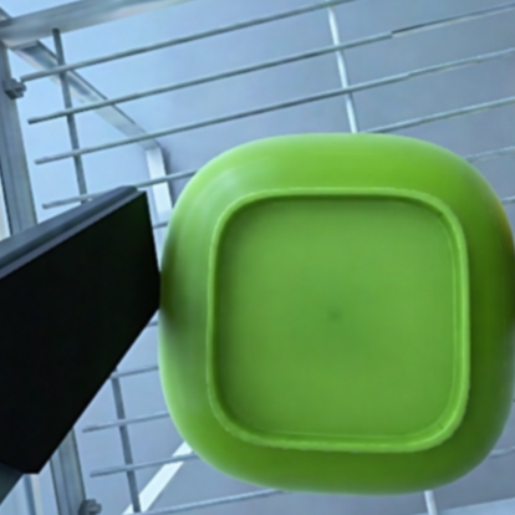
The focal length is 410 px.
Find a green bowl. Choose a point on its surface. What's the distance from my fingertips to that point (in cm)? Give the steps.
Where the fingertips would meet: at (334, 248), depth ~ 9.5 cm
Green bowl: at (274, 276), depth ~ 8.1 cm
Forward = object depth - fingertip depth = 8.1 - 9.5 = -1.4 cm
Right of the fingertips ~ -1.3 cm
Down from the fingertips ~ 0.6 cm
Distance = sqrt(forward**2 + right**2 + down**2) = sqrt((-1.4)**2 + (-1.3)**2 + 0.6**2) = 2.0 cm
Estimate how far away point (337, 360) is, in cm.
7.9
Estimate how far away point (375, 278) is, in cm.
7.9
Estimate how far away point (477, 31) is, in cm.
29.6
